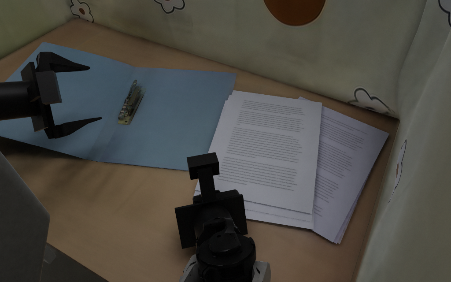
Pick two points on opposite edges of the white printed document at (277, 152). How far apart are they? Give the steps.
Real size ≈ 21.0 cm
Edges: (211, 143), (317, 158)
Apparent size = √((317 - 211)² + (158 - 143)²) = 107 px
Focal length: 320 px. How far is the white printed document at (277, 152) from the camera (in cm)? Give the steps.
Depth = focal length · real size / apparent size = 320 · 21.0 / 107 = 62.8 cm
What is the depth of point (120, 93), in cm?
78.9
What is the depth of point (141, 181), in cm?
61.6
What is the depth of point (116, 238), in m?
0.54
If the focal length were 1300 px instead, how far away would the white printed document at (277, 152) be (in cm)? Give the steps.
Depth = focal length · real size / apparent size = 1300 · 21.0 / 107 = 255.1 cm
